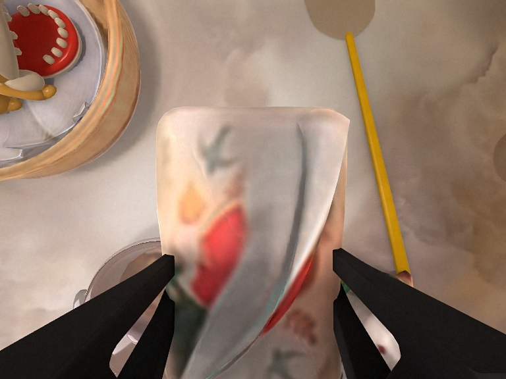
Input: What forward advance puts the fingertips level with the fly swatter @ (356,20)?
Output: About 9.8 in.
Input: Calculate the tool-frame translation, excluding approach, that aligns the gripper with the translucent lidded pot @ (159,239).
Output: The gripper should go 3.8 in left and 2.3 in down.
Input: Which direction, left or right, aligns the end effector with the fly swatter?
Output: Right.
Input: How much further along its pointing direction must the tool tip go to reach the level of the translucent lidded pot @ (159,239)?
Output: It's 2.9 in.
